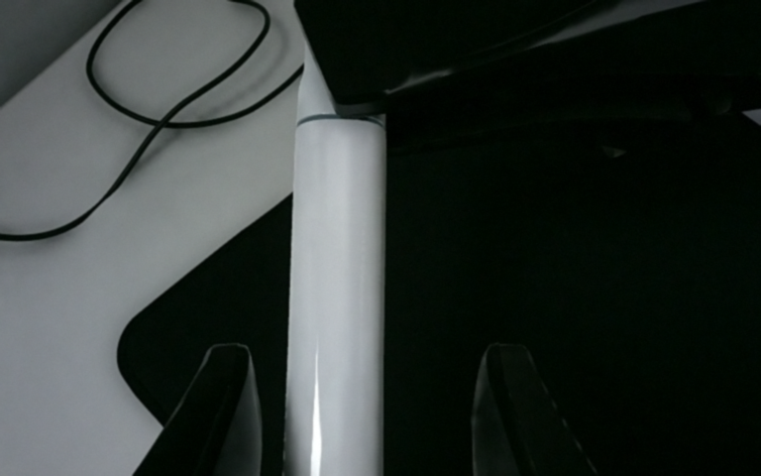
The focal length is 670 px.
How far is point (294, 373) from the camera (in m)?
0.103
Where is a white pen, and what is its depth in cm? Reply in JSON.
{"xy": [317, 409], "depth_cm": 10.1}
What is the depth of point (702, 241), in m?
0.278
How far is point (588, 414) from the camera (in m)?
0.245
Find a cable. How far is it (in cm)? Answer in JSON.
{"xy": [84, 216], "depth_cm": 28.2}
